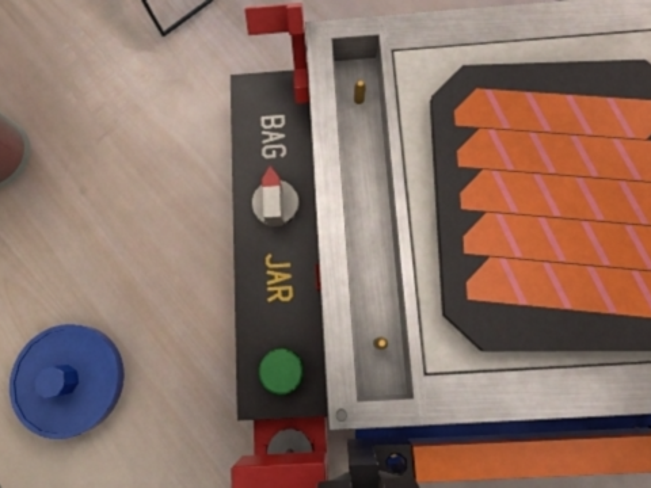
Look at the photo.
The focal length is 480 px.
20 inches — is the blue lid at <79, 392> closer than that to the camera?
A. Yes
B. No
A.
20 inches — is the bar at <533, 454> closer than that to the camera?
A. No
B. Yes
B.
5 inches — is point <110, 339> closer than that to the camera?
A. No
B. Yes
A.
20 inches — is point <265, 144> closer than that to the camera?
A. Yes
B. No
A.
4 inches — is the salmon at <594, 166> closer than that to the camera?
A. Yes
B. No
B.
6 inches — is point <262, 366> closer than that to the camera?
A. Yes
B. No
B.
